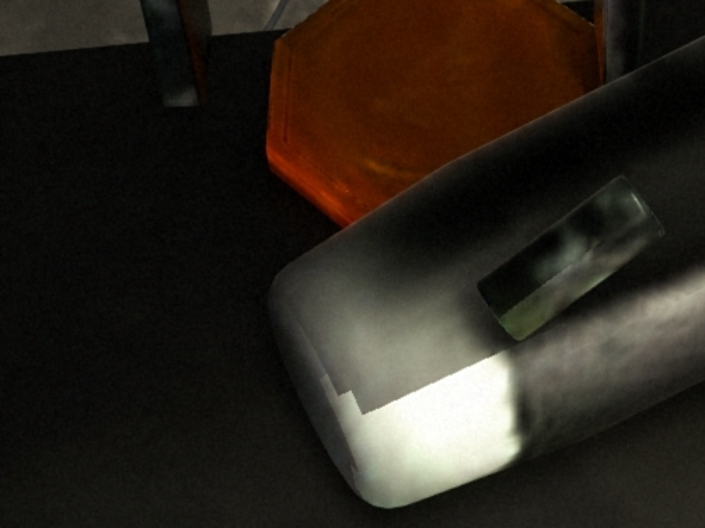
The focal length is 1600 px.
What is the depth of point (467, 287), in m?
0.230
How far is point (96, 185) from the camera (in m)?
0.299
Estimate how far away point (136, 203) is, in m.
0.297
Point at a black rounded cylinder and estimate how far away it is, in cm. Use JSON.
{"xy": [613, 262], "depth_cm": 20.8}
